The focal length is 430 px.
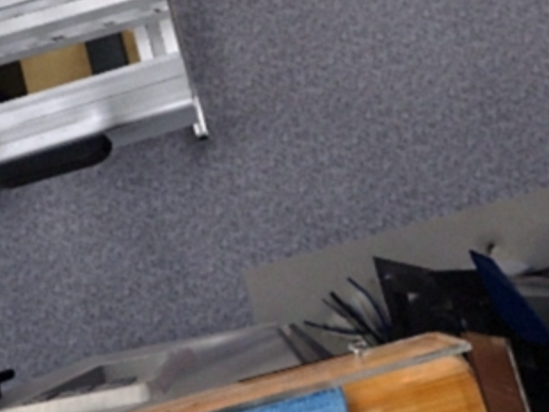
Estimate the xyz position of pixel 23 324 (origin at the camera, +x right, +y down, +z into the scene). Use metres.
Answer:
(-0.463, 0.219, 0.729)

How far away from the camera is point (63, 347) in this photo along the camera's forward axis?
2.379 feet

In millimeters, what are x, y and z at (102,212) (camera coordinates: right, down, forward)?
(-326, 17, 779)

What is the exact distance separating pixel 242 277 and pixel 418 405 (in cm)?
61.0

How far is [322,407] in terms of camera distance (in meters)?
0.16

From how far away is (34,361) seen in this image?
717mm

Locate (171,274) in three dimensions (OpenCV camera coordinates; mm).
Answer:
(-194, 130, 763)

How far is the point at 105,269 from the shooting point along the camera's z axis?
2.488ft

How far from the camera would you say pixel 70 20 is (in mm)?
199

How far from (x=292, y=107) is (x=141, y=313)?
0.47 metres

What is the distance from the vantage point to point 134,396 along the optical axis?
0.27 m

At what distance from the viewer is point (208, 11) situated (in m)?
0.87

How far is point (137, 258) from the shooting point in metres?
0.77

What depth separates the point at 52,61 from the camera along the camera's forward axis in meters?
0.74

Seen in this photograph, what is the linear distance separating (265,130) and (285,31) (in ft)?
0.65
